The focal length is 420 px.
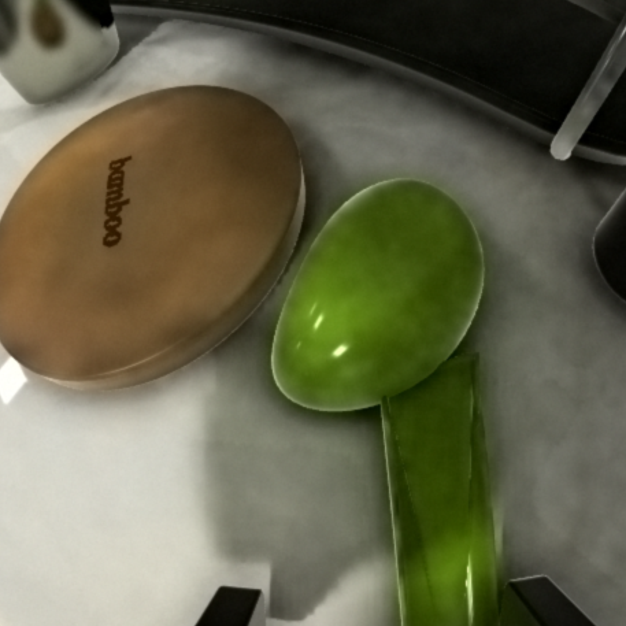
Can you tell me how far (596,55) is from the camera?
0.128 m

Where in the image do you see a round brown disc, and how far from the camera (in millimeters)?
(151, 174), 104 millimeters

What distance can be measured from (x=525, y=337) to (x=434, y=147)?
0.062m

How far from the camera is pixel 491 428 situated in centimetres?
7.9

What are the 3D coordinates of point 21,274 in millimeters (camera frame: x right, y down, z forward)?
(-79, -12, 96)

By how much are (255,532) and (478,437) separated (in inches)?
1.90

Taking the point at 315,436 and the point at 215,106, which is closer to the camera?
the point at 315,436

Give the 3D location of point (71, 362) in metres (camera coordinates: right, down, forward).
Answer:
(-0.054, 0.010, 0.083)

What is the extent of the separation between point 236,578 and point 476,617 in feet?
0.158

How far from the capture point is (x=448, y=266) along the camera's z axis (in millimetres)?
75

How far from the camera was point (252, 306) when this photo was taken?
0.092 meters

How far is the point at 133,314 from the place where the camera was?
86 millimetres

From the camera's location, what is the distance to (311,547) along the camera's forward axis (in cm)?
7.3

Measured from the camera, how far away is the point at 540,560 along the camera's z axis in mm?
66

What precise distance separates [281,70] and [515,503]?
152 millimetres

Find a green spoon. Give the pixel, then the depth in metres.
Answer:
[412,255], 0.075 metres

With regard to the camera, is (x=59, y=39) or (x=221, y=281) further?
(x=59, y=39)

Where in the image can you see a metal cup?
(40,33)

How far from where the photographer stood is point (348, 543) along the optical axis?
0.073 m

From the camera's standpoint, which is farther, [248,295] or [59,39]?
[59,39]
